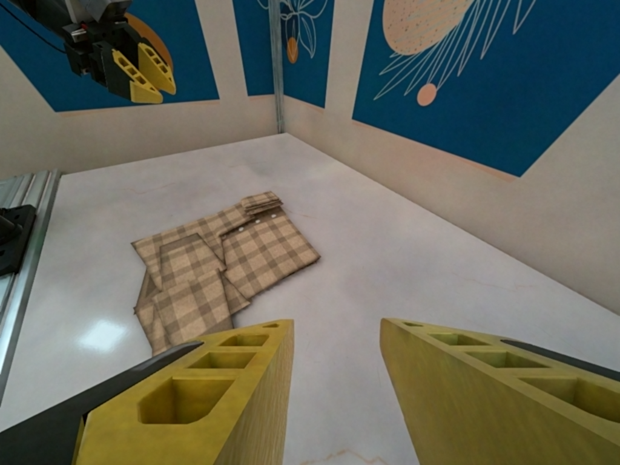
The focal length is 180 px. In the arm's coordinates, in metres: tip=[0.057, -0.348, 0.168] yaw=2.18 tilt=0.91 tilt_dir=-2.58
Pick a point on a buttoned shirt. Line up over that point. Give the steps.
Buttoned shirt: pixel (182, 300)
Going straight down, the gripper lands at: (311, 383)
Offset right in the image ≈ -0.183 m
Offset up in the image ≈ 0.090 m
Image right, in the arm's axes = (cos(yaw), sin(yaw)) = (cos(2.18), sin(2.18)) = (-0.572, 0.820)
Image up, in the arm's axes = (-sin(yaw), cos(yaw)) = (-0.820, -0.572)
Move = offset right × image right + offset up × image up = -0.183 × (-0.572, 0.820) + 0.090 × (-0.820, -0.572) = (0.031, -0.202) m
Target = tip + move = (0.057, -0.348) + (0.031, -0.202) = (0.088, -0.550) m
Distance to move = √(0.031² + (-0.202)²) = 0.204 m
Lined up to begin with (within 0.02 m)? 0.204 ≥ 0.02, so no
